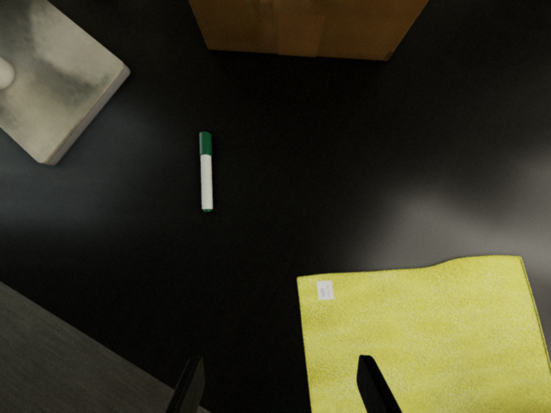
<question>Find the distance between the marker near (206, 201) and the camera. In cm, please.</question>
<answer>27 centimetres.</answer>
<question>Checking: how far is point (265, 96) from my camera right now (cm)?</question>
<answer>30 centimetres.</answer>
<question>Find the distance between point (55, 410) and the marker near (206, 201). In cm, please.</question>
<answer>175 centimetres.</answer>
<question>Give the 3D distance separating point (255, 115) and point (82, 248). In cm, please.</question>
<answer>37 centimetres.</answer>
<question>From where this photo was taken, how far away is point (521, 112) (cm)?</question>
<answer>30 centimetres.</answer>
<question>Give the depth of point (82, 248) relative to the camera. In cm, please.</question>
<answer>28 centimetres.</answer>
